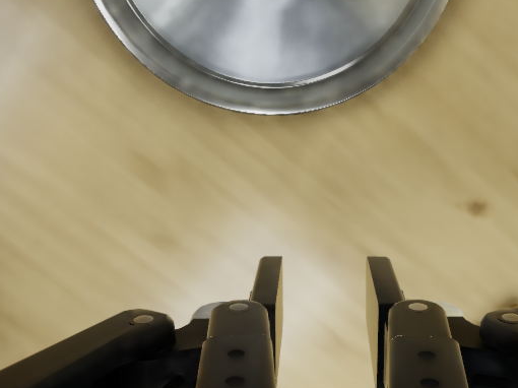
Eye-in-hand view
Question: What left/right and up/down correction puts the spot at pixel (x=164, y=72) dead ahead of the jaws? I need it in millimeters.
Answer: Getting the TCP in line with the spot at pixel (x=164, y=72) takes 50mm left and 60mm up.

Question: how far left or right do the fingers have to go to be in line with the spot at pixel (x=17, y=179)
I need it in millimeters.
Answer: The off-center distance of the spot at pixel (x=17, y=179) from the gripper centerline is 102mm left.

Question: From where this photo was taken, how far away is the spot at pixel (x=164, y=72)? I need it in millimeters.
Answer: The picture puts the spot at pixel (x=164, y=72) at a depth of 203mm.

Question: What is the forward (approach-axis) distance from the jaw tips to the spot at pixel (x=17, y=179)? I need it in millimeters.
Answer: In the gripper's forward direction, the gap from the tips to the spot at pixel (x=17, y=179) measures 41mm.

